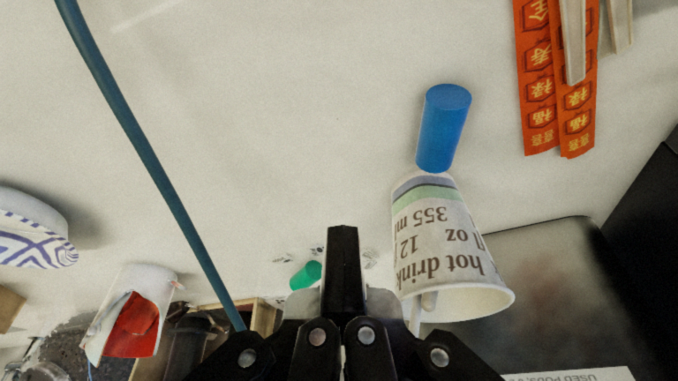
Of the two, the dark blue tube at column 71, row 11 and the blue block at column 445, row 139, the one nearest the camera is the dark blue tube.
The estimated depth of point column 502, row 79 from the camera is 20.1 cm.
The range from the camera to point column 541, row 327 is 28.9 cm.
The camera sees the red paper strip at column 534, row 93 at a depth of 20.3 cm.
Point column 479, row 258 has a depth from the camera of 20.8 cm.
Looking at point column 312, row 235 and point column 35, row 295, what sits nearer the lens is point column 312, row 235.
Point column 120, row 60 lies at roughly 18.8 cm from the camera.
